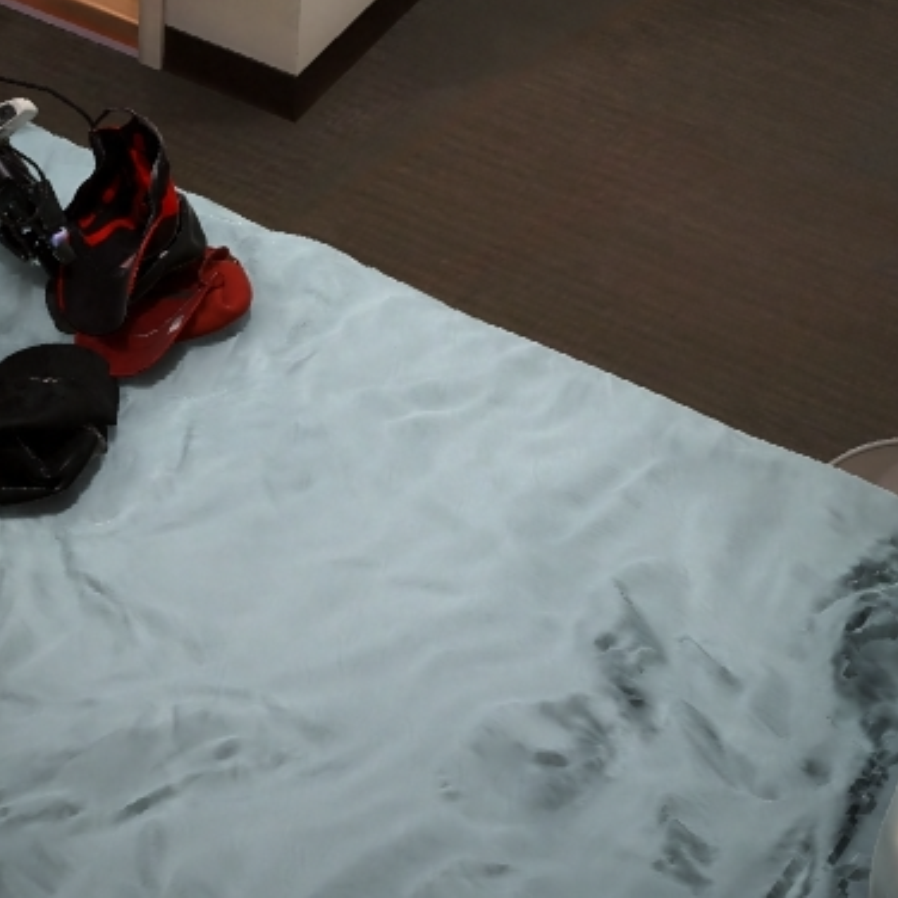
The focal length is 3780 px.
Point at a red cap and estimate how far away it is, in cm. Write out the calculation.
Position in the image: (225, 290)
Opposite edges: (105, 360), (243, 269)
Size in pixels = sqrt((243 - 105)^2 + (360 - 269)^2) = 165 px
Actual size ≈ 21.4 cm
Depth = focal length * actual size / size in pixels = 3780 * 21.4 / 165 = 490.3 cm
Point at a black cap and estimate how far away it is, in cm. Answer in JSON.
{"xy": [68, 378], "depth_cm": 457.7}
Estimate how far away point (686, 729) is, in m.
4.26
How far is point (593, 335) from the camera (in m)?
6.01
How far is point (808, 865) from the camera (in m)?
4.11
